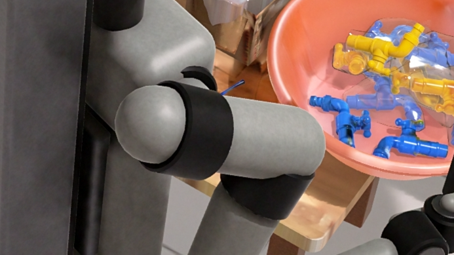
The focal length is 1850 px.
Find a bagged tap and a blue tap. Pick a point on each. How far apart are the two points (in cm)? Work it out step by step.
Bagged tap: at (445, 95), depth: about 257.4 cm
Blue tap: at (436, 150), depth: about 256.7 cm
Gap across the image: about 7.7 cm
Depth gap = 257.4 - 256.7 = 0.7 cm
Distance = sqrt(gap across the image^2 + depth gap^2) = sqrt(7.7^2 + 0.7^2) = 7.7 cm
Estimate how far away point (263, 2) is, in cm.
262.7
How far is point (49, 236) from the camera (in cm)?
207.1
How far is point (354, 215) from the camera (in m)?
2.96
